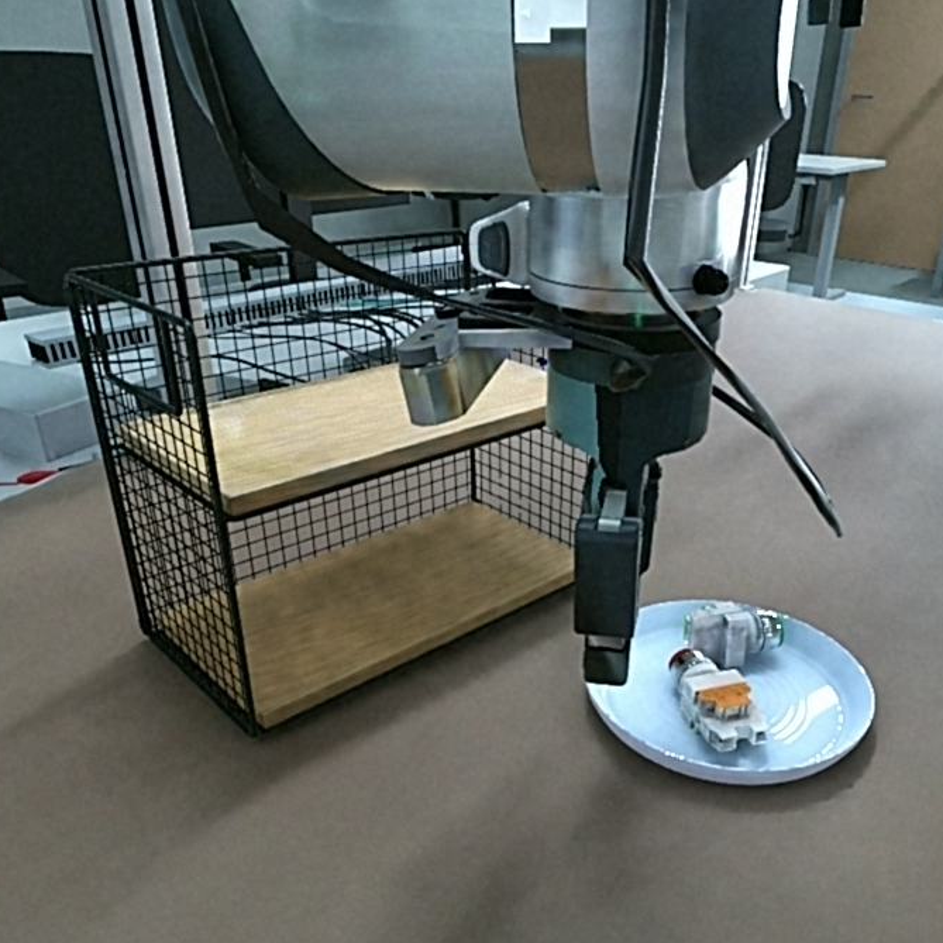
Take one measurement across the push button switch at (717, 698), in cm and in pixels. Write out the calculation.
Physical size ≈ 4.5 cm
Edge pixels: (682, 717), (745, 684)
Size in the image = √((745 - 682)² + (717 - 684)²) = 71 px
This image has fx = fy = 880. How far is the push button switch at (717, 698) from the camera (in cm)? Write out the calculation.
Depth = focal length · physical size / size in the image = 880 · 4.5 / 71 = 55.8 cm
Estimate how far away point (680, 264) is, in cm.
33.6
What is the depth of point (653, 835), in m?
0.480
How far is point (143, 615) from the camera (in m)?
0.617
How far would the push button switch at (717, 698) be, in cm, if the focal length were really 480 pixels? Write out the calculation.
Depth = focal length · physical size / size in the image = 480 · 4.5 / 71 = 30.4 cm
